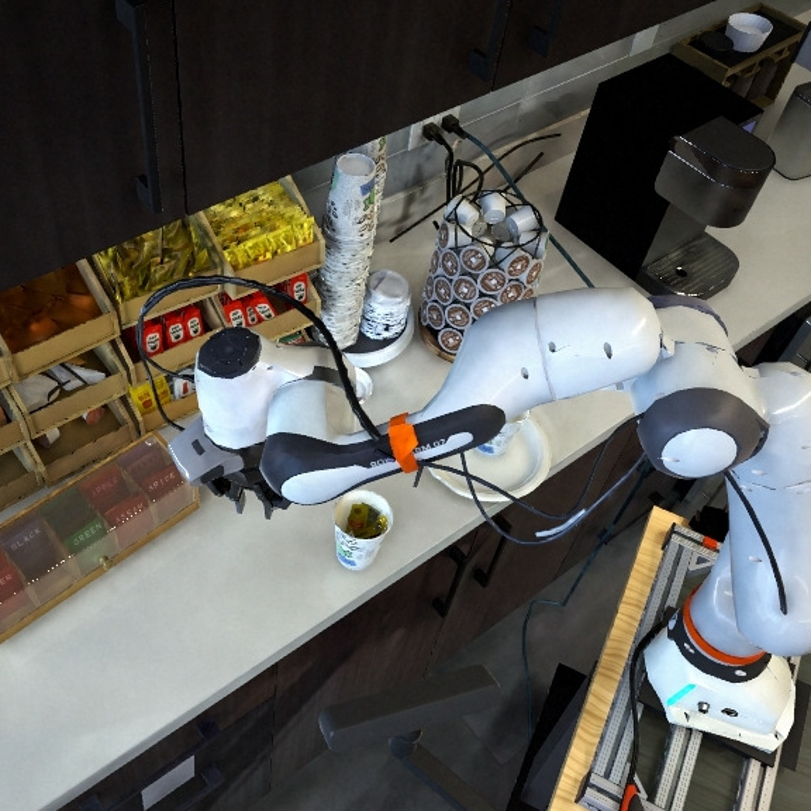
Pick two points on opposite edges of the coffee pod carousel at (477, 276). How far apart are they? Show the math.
Physical size: about 31.5 cm
Endpoints: (449, 361), (506, 191)
Apparent size = sqrt((506 - 449)^2 + (361 - 191)^2) = 179 px
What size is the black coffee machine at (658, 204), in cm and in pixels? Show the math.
Physical size: about 40.1 cm
Endpoints: (632, 279), (704, 74)
Apparent size = sqrt((704 - 632)^2 + (279 - 74)^2) = 217 px
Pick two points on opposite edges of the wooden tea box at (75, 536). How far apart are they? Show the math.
Physical size: about 14.2 cm
Endpoints: (47, 495), (101, 574)
Apparent size = sqrt((101 - 47)^2 + (574 - 495)^2) = 96 px
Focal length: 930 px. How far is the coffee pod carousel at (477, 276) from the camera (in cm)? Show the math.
Distance from the camera = focal length * physical size / apparent size = 930 * 31.5 / 179 = 163.7 cm
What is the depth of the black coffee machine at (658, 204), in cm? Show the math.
Distance from the camera = focal length * physical size / apparent size = 930 * 40.1 / 217 = 171.9 cm
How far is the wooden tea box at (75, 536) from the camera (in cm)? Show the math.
Distance from the camera = focal length * physical size / apparent size = 930 * 14.2 / 96 = 137.6 cm
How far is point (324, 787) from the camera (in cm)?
204.9
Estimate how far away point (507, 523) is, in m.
1.605
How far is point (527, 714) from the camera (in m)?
2.184
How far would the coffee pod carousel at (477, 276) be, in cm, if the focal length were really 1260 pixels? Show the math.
Distance from the camera = focal length * physical size / apparent size = 1260 * 31.5 / 179 = 221.7 cm
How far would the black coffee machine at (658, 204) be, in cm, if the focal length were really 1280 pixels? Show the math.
Distance from the camera = focal length * physical size / apparent size = 1280 * 40.1 / 217 = 236.5 cm
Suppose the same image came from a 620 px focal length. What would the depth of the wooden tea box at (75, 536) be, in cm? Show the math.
Distance from the camera = focal length * physical size / apparent size = 620 * 14.2 / 96 = 91.7 cm
